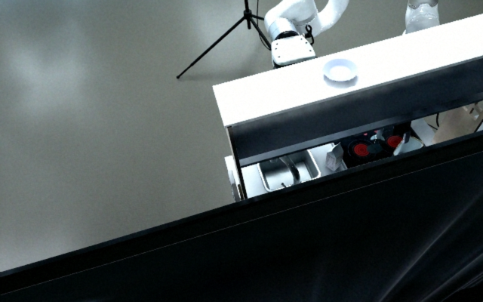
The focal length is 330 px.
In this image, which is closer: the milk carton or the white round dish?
The white round dish.
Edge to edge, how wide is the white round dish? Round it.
7 centimetres.
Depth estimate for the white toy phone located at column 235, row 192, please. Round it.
91 centimetres.
